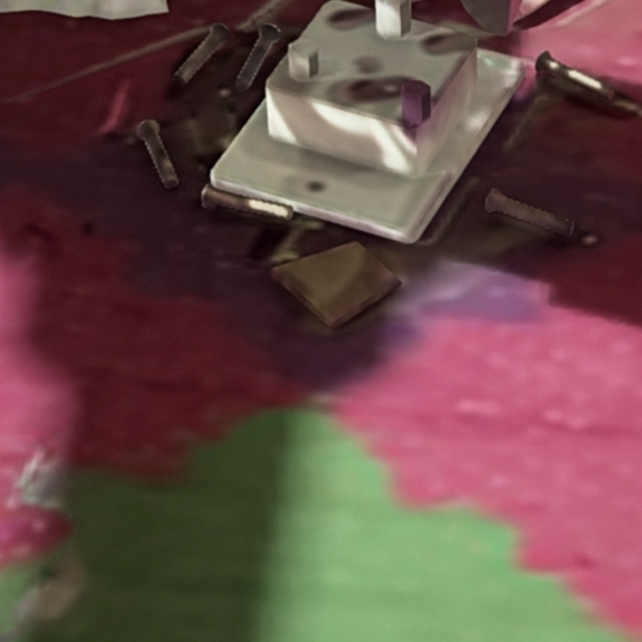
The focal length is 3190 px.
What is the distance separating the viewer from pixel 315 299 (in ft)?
1.866

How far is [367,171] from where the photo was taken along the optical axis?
594 mm

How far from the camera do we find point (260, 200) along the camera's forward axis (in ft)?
1.931

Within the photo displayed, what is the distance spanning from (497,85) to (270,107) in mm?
46

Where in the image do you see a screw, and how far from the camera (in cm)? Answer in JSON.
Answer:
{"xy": [499, 200], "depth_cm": 58.6}

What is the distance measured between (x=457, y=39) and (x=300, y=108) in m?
0.034

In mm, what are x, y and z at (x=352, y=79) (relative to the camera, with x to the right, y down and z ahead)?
(6, -45, 596)

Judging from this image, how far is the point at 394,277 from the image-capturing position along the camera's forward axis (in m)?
0.573

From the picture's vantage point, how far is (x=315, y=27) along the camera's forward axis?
0.609m

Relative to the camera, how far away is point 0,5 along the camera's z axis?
25.29 inches

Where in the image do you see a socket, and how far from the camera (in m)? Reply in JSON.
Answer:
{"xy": [352, 97], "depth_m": 0.592}

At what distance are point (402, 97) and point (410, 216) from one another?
0.022 m

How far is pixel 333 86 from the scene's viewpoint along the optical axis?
594 mm

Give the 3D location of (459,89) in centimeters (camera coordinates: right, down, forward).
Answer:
(2.6, -4.4, 60.1)

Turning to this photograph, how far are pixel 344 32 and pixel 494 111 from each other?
32mm

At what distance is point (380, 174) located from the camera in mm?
593
